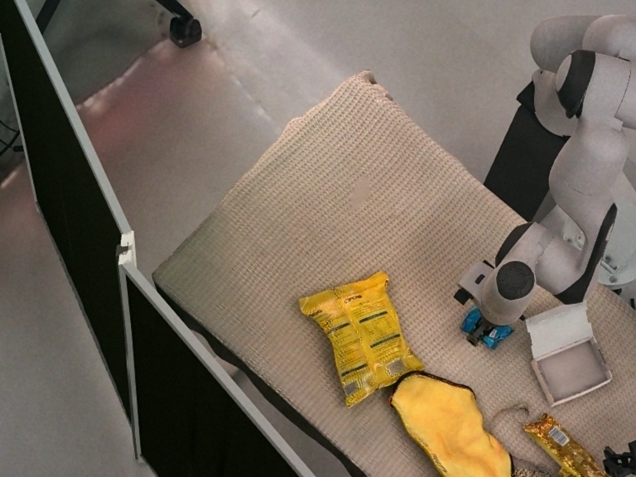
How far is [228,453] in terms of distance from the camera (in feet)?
11.75

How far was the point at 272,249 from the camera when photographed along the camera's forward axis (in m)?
4.20

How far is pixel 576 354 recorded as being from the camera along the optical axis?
417.5 centimetres

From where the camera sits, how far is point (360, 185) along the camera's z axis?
4243 mm

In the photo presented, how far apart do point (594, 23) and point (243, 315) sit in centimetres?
90.1

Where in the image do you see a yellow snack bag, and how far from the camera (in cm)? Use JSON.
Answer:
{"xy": [358, 337], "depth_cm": 410.0}

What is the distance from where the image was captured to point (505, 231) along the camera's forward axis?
4.23 meters

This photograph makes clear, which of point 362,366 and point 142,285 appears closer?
point 142,285

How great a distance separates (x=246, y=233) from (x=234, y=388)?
113.8 cm

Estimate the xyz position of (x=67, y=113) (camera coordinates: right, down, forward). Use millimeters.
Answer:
(-376, -188, 3186)

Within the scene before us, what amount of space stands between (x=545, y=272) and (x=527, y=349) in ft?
1.09

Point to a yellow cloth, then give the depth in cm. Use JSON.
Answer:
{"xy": [442, 409], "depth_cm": 410.0}

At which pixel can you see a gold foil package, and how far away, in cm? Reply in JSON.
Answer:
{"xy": [564, 448], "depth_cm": 407.2}

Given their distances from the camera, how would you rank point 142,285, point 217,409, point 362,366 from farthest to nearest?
point 362,366 > point 217,409 > point 142,285

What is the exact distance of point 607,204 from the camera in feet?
12.27

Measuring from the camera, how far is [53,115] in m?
3.49

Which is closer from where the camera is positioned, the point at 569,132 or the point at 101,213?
the point at 101,213

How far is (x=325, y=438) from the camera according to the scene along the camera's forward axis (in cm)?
411.1

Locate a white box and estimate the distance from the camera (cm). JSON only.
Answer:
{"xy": [567, 364], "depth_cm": 416.8}

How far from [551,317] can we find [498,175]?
69.9cm

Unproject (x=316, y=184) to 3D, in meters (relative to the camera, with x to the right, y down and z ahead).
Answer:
(-0.002, -0.108, 4.238)

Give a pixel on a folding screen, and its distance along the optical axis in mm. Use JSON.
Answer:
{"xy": [167, 391], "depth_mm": 3679}
